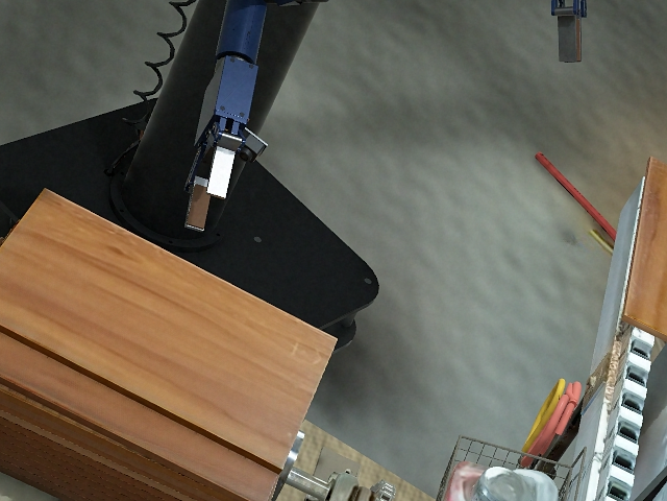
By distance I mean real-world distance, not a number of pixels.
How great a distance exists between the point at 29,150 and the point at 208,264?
332 mm

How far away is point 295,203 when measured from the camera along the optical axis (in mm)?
2860

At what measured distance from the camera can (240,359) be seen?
1859mm

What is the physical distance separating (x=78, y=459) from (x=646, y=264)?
2.496ft

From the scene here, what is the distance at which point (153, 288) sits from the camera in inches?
74.26

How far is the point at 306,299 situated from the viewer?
2.690 meters

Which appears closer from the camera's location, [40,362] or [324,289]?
[40,362]

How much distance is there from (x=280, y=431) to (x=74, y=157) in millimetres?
1040

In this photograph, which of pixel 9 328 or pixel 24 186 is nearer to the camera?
pixel 9 328

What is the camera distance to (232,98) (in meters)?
1.956

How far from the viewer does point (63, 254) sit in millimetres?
1868

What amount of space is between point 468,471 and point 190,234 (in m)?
0.870

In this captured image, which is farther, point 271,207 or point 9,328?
point 271,207

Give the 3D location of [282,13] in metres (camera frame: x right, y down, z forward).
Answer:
(-0.070, -0.327, 2.400)

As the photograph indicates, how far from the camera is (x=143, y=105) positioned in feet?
9.495

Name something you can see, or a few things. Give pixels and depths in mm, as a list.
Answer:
- brown wood panel (108, 302): 1842 mm

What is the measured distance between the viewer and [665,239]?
217.7cm

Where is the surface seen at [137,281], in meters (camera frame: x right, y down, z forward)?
(-0.213, 0.033, 1.884)
